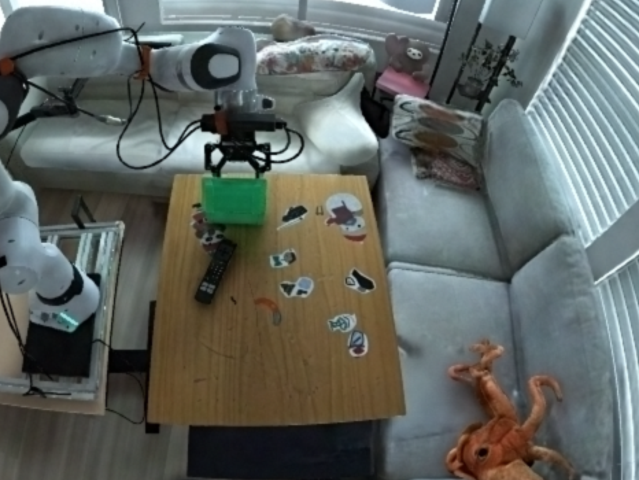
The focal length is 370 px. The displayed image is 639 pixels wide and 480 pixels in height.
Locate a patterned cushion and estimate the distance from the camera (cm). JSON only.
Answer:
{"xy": [421, 118], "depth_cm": 170.1}

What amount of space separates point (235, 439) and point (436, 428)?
26.91 inches

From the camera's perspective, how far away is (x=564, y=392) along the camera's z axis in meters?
1.023

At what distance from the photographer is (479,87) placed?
193.2cm

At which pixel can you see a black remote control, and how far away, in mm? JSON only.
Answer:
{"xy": [215, 264], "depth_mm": 758}

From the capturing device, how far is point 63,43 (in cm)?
34.9

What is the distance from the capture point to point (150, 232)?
182.2 centimetres

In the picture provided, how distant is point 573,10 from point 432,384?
5.965ft

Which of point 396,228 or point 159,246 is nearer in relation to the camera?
point 396,228

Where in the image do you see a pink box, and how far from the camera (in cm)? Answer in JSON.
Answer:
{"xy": [409, 85], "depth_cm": 189.1}

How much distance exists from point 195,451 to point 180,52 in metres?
1.090

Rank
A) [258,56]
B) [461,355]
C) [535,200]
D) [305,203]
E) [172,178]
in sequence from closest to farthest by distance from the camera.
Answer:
[305,203], [461,355], [535,200], [258,56], [172,178]

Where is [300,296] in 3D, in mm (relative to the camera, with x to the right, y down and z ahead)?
(-38, 118, 767)

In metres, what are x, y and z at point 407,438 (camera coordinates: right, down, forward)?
(0.315, 0.657, 1.107)

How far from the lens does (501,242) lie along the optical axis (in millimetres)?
1632

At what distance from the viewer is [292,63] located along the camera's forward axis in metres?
1.636

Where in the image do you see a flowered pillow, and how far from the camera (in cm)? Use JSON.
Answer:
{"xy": [311, 47], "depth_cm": 162.7}

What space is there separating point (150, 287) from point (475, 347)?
144.8 centimetres

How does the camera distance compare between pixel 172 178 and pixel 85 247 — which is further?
pixel 172 178

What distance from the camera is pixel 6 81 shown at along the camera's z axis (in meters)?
0.306

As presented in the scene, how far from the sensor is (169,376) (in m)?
0.632
